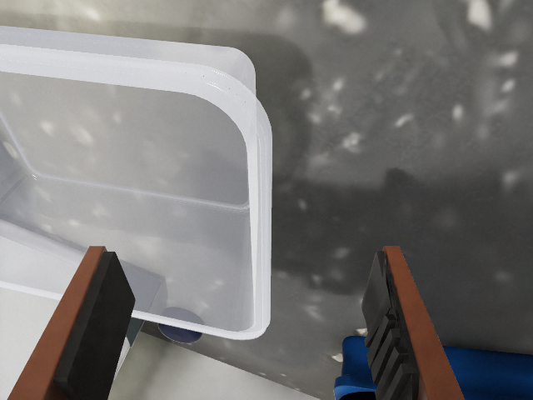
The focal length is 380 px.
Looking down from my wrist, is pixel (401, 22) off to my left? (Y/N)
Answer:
N
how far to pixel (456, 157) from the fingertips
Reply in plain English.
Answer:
Close to 3.6 inches.
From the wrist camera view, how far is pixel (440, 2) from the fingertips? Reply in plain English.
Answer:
approx 3.9 inches
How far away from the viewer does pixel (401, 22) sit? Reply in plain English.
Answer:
Around 4.6 inches.
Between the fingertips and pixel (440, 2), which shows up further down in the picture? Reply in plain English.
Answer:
In the picture, the fingertips appear further down.
